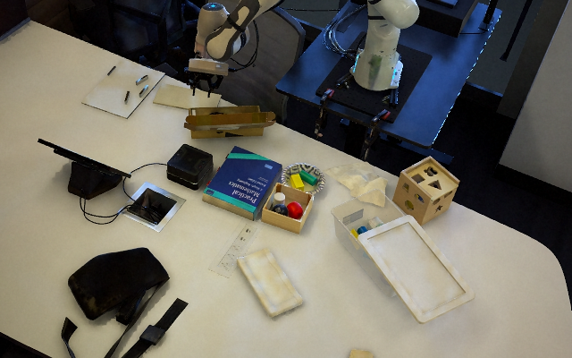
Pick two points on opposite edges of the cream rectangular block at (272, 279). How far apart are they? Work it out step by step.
True span ≈ 11.2 cm
Edge pixels: (253, 291), (284, 272)
Apparent span = √((284 - 253)² + (291 - 272)²) = 36 px
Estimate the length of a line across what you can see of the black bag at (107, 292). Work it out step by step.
True span ≈ 27.4 cm
Edge pixels: (88, 319), (142, 247)
Apparent span = √((142 - 88)² + (319 - 247)²) = 90 px
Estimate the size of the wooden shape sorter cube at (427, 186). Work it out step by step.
True span ≈ 19.9 cm
Edge pixels: (405, 212), (444, 168)
Apparent span = √((444 - 405)² + (212 - 168)²) = 59 px
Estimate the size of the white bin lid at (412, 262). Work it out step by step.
True span ≈ 33.3 cm
Edge pixels: (384, 224), (449, 312)
Apparent span = √((449 - 384)² + (312 - 224)²) = 109 px
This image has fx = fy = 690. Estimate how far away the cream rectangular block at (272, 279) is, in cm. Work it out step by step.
Distance = focal length × true span / apparent span = 690 × 11.2 / 36 = 214.7 cm
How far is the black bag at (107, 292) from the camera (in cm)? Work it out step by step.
Distance = focal length × true span / apparent span = 690 × 27.4 / 90 = 210.1 cm
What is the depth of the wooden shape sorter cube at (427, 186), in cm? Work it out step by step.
Distance = focal length × true span / apparent span = 690 × 19.9 / 59 = 232.7 cm
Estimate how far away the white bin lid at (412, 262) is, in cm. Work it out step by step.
Distance = focal length × true span / apparent span = 690 × 33.3 / 109 = 210.8 cm
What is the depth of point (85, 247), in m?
2.117
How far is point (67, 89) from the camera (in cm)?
261.1
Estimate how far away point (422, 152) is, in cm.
353.4
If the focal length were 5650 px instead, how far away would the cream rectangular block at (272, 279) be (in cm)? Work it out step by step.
Distance = focal length × true span / apparent span = 5650 × 11.2 / 36 = 1757.8 cm
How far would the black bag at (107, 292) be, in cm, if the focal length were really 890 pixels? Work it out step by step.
Distance = focal length × true span / apparent span = 890 × 27.4 / 90 = 271.0 cm
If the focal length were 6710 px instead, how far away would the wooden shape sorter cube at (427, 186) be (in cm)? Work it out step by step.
Distance = focal length × true span / apparent span = 6710 × 19.9 / 59 = 2263.2 cm
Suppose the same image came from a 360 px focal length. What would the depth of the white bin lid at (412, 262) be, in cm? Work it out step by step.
Distance = focal length × true span / apparent span = 360 × 33.3 / 109 = 110.0 cm
